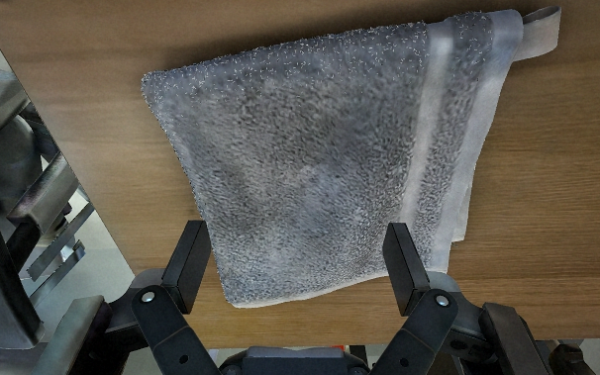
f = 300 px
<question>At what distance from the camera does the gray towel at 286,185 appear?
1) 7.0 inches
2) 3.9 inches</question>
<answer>1</answer>
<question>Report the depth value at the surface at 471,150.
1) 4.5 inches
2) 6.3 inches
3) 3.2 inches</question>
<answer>2</answer>
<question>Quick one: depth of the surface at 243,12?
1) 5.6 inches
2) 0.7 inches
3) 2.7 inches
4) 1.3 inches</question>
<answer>1</answer>
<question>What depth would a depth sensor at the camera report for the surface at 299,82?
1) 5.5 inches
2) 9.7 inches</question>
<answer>1</answer>
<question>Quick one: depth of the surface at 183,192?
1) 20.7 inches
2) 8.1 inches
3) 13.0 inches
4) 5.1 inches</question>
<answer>2</answer>
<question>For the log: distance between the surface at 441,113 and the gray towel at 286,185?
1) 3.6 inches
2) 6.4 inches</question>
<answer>1</answer>
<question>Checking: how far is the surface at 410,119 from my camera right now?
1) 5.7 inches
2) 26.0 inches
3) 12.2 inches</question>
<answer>1</answer>
